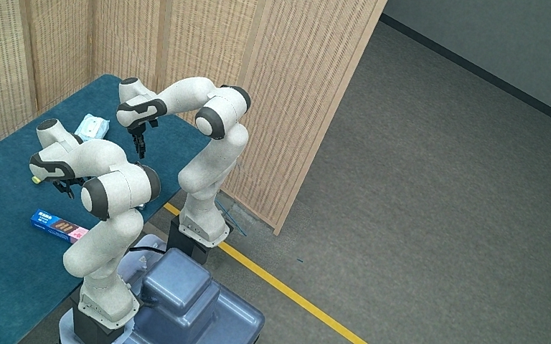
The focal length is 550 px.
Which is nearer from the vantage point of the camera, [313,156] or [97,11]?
[313,156]

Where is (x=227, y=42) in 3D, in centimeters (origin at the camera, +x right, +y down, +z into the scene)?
(-23.2, -62.9, 265.3)

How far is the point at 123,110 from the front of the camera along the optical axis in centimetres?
195.3

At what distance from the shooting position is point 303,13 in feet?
7.552

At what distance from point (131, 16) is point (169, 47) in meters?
0.271

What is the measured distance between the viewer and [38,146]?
2363 mm

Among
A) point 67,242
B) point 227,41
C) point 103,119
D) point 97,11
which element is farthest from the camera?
point 97,11

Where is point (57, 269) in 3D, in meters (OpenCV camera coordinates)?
(-0.813, 0.365, 2.034)

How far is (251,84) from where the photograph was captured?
2700 millimetres

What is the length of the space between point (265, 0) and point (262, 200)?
3.976 ft

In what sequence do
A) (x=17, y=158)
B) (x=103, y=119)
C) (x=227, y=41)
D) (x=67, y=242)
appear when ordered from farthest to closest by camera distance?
1. (x=227, y=41)
2. (x=103, y=119)
3. (x=17, y=158)
4. (x=67, y=242)

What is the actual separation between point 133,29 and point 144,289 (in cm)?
157.2

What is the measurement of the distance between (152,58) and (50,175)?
1.542 m

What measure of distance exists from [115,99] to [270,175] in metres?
0.914

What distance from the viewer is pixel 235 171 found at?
3164 millimetres

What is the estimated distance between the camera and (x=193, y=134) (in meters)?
2.632

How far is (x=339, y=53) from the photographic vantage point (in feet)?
7.576

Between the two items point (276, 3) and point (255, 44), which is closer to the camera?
point (276, 3)

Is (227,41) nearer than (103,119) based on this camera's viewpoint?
No

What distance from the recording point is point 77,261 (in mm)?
1654

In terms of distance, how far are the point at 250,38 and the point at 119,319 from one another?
1364mm

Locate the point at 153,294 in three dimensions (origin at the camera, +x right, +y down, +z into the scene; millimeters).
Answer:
(-463, 468, 2079)

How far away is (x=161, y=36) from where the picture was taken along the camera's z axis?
2.932m
